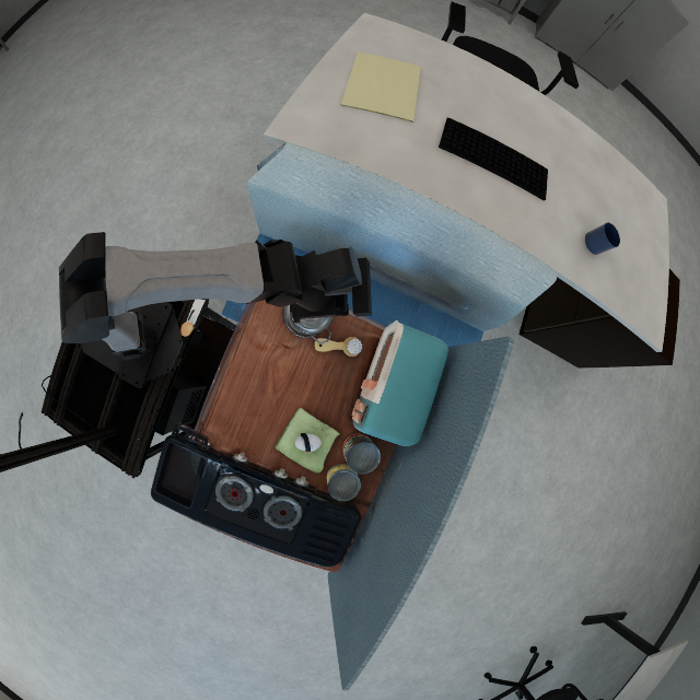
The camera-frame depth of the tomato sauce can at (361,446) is 65.8 cm.
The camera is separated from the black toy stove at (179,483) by 66.6 cm.
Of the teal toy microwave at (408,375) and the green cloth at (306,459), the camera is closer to the teal toy microwave.
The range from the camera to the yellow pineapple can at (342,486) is 67.5 cm.
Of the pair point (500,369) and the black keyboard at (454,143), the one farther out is the black keyboard at (454,143).
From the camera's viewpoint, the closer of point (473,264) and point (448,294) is point (473,264).
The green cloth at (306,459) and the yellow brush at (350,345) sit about 26.4 cm from each other.
